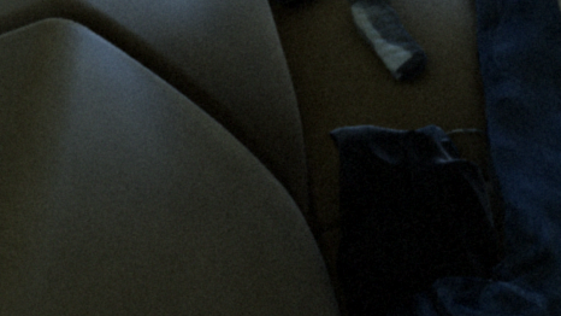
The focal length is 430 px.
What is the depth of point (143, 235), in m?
0.24
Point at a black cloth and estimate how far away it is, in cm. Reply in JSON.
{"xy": [440, 211], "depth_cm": 42.8}
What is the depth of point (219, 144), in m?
0.37
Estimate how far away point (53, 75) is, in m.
0.28
